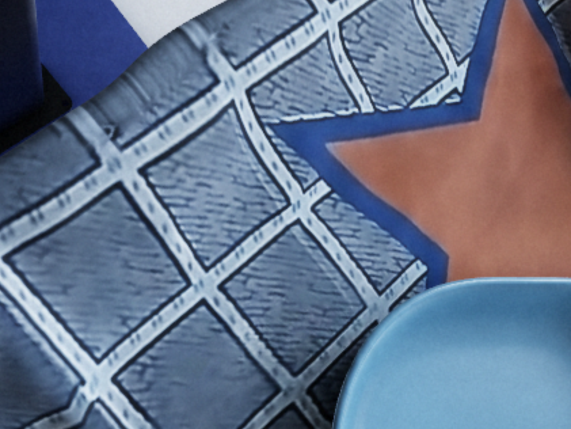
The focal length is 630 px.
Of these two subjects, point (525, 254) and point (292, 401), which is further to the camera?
point (525, 254)

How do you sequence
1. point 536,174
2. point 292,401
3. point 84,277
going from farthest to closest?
point 536,174, point 292,401, point 84,277

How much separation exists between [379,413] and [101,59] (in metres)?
0.629

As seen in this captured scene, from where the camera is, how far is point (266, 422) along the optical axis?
0.193 metres

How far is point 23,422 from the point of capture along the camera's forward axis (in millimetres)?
166

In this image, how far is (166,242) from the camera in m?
0.181

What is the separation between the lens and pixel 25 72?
571mm

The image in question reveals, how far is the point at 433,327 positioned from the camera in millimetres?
209

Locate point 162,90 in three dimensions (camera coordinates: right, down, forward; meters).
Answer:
(-0.033, -0.034, 0.176)

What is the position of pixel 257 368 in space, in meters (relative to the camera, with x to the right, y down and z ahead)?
(-0.009, 0.048, 0.194)

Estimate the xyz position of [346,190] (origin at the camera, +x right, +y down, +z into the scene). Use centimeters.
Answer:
(2.1, -0.8, 21.2)

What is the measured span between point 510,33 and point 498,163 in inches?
2.03

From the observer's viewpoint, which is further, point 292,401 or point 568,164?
point 568,164

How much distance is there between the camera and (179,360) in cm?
18.6

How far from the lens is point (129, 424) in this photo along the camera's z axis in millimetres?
179

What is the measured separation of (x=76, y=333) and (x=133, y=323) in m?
0.016

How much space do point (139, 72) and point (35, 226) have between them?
0.049 m

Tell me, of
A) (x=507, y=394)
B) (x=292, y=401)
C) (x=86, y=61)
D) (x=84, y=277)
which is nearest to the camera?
(x=84, y=277)

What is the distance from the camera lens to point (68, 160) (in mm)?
165

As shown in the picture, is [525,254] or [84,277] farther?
[525,254]

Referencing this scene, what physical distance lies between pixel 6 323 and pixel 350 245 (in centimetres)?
10.5

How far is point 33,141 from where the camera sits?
0.164m

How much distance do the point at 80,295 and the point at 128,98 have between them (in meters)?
0.055
